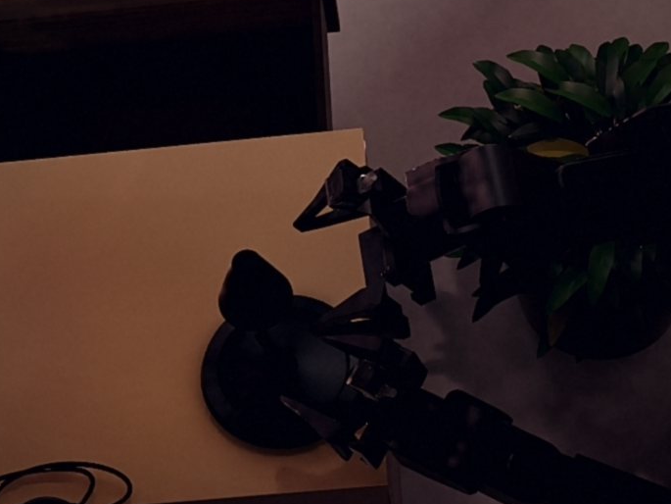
What depth would a depth sensor at the camera report for the spot at pixel <458, 217>? Round it.
Answer: 1.4 m
what's the real distance the spot at pixel <233, 396> to the spot at pixel <601, 205>
Round it.
Answer: 0.4 m
From the spot at pixel <175, 44>, how far is the spot at pixel <533, 196>? Round it.
Answer: 0.8 m
Give the depth of the spot at pixel <601, 205> relative to the camera. Round it.
Answer: 1.4 m
Is the spot at pixel <233, 396> further away from the camera than the spot at pixel <533, 196>? (Y/N)
Answer: Y
If I'm looking through this camera, how far away is the spot at pixel <453, 174>? Round it.
Answer: 1.4 m
I'm trying to figure out if the spot at pixel <493, 158> or the spot at pixel <175, 44> is closer to the camera. Which?
Answer: the spot at pixel <493, 158>
